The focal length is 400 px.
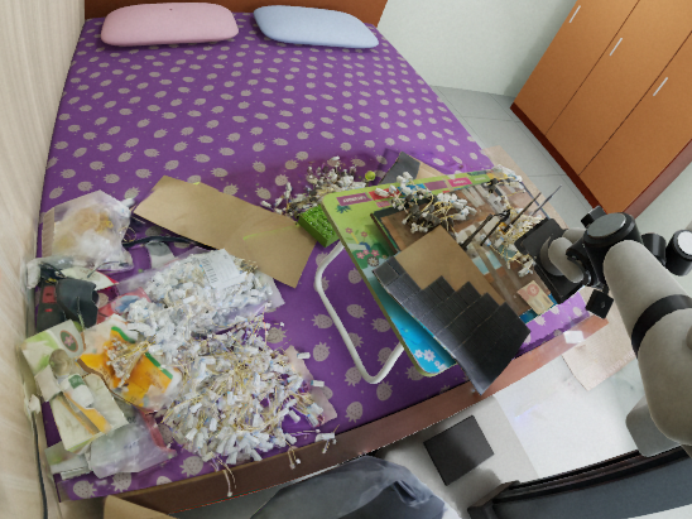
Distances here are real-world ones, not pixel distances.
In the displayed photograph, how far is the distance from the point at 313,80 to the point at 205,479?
139.6 centimetres

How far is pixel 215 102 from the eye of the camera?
4.032 ft

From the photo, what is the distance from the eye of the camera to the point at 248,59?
1.44m

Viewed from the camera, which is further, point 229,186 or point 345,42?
point 345,42

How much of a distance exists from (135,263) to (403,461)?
854mm

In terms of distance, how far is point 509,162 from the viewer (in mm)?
2388

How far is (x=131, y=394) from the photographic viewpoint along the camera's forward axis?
0.62 metres

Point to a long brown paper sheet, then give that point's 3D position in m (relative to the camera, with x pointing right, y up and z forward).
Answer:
(210,226), at (-0.330, 0.079, 0.938)

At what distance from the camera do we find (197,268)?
0.82 m

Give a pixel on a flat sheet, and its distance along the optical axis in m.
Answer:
[488, 335], 0.644 m

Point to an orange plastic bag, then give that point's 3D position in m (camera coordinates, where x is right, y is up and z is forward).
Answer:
(143, 387), at (-0.366, -0.229, 0.638)

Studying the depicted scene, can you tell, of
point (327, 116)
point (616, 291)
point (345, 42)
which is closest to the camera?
point (616, 291)

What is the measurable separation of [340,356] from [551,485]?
0.60 metres

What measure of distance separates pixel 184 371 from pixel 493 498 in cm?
85.7

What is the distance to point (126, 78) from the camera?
3.899 ft

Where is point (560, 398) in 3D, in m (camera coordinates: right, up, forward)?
(0.913, -0.604, 1.488)

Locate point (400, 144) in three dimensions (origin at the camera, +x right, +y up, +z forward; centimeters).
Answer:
(19.3, 40.7, 137.4)

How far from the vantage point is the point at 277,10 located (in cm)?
161.5

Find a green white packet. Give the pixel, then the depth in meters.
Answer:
(59, 336), 0.605 meters

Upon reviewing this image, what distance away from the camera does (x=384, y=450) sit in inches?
40.49

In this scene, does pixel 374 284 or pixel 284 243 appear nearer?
pixel 374 284
